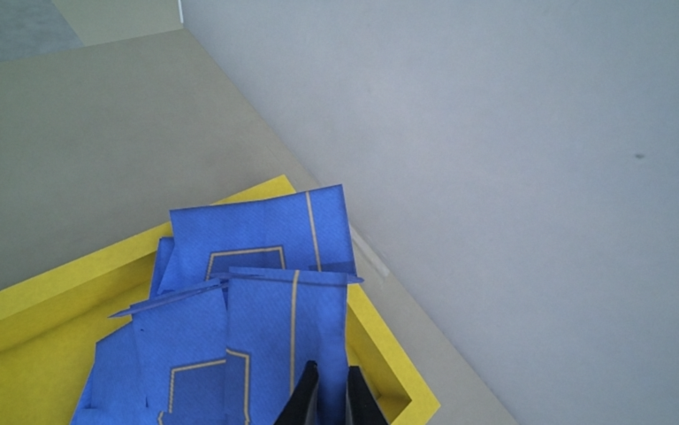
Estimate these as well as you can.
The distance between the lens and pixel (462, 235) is 31.2 cm.
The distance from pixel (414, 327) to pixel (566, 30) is 34.3 cm.
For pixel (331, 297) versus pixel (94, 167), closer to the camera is pixel (331, 297).
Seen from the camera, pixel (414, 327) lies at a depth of 40.2 cm.
